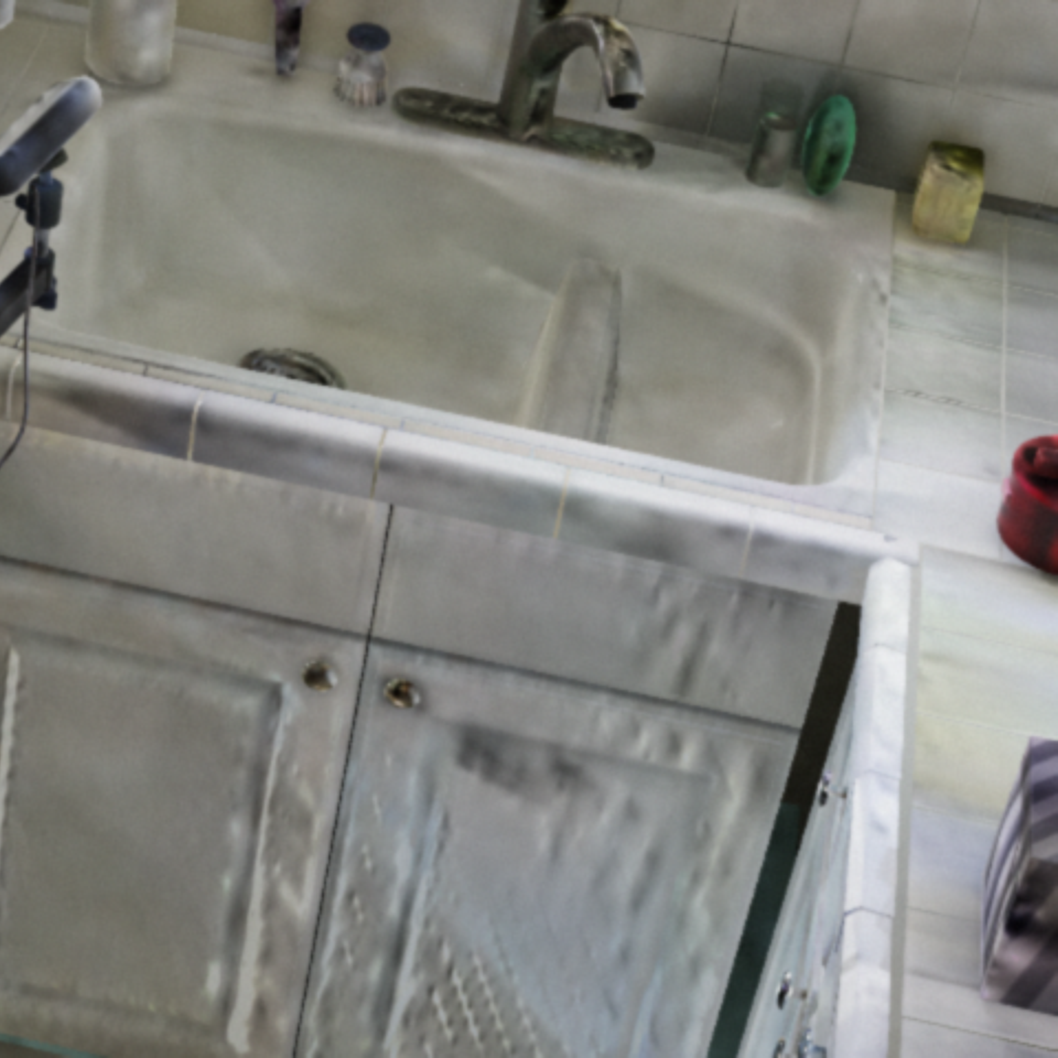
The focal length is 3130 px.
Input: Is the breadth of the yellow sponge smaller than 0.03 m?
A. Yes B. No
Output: B.
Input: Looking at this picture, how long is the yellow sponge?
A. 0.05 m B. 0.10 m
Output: B.
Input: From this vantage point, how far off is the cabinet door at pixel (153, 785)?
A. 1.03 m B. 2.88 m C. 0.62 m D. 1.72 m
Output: B.
